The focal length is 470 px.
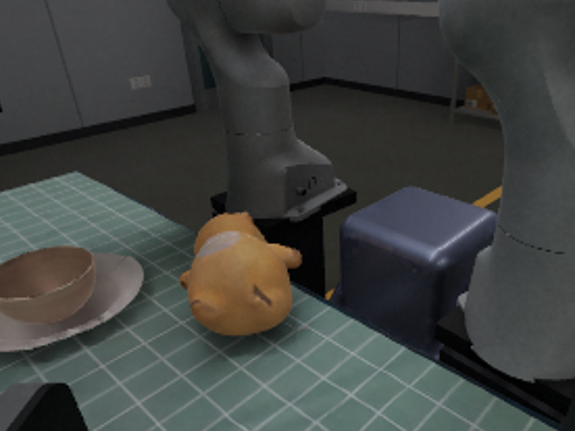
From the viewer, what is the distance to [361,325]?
0.550m

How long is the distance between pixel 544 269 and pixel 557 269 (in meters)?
0.010

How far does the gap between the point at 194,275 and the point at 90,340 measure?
0.156 m

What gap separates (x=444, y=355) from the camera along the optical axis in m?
0.500

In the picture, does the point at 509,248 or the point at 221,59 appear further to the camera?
the point at 221,59

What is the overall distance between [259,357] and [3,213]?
63.5 centimetres

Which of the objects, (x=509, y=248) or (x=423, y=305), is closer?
(x=509, y=248)

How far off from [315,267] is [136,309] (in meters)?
0.352

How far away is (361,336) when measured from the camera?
0.533 meters

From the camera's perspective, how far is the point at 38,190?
1010 mm

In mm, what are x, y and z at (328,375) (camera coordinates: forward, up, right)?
(484, -170, 44)

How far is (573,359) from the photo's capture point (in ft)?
1.344

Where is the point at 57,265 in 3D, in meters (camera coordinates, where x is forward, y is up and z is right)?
(0.659, -0.068, -0.294)

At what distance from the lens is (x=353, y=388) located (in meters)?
0.462

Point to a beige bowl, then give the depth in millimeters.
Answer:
(51, 288), 654 millimeters

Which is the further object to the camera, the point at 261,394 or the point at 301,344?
the point at 301,344

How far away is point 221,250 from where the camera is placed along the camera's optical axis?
52.2cm

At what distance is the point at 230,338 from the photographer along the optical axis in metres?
0.554
